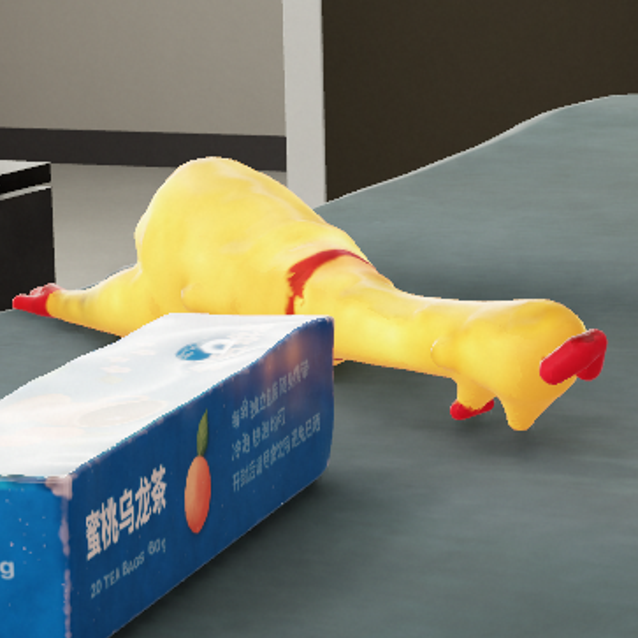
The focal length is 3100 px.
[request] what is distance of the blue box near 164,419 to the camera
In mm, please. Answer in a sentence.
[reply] The depth of the blue box near 164,419 is 781 millimeters.
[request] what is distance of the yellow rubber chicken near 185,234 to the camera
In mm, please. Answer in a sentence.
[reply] The depth of the yellow rubber chicken near 185,234 is 1078 millimeters.
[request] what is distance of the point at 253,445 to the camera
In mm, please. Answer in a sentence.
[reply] The depth of the point at 253,445 is 848 millimeters.
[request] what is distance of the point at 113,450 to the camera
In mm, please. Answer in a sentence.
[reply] The depth of the point at 113,450 is 748 millimeters.
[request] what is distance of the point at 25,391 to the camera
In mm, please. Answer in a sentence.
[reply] The depth of the point at 25,391 is 818 millimeters.
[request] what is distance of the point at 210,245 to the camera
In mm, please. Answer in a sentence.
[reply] The depth of the point at 210,245 is 1068 millimeters.
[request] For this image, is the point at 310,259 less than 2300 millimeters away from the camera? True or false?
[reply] true
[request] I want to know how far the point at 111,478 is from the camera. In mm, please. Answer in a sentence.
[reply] The camera's distance to the point at 111,478 comes out to 747 millimeters.
